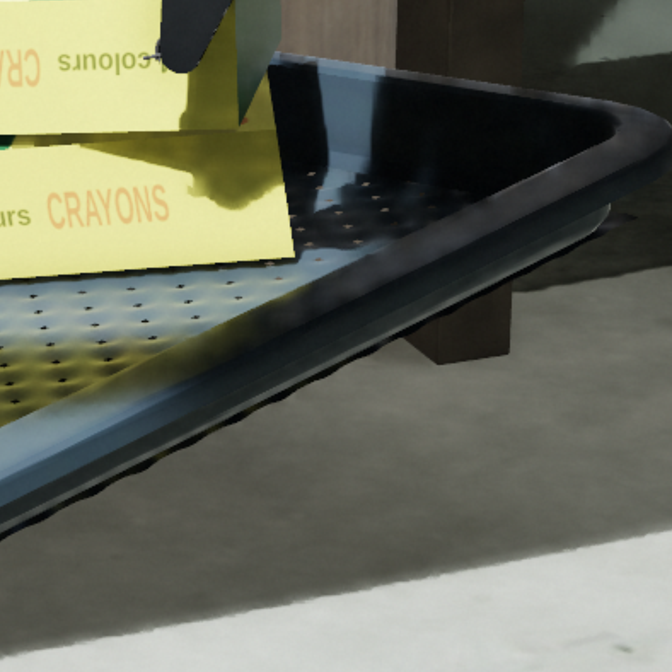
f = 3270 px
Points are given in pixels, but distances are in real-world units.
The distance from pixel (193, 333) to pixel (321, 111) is 112 millimetres.
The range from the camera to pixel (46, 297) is 674 millimetres.
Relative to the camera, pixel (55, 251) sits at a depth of 680 millimetres.
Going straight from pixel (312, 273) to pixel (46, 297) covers 55 millimetres.
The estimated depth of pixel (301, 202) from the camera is 721 millimetres.
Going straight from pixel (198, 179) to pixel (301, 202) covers 51 millimetres.
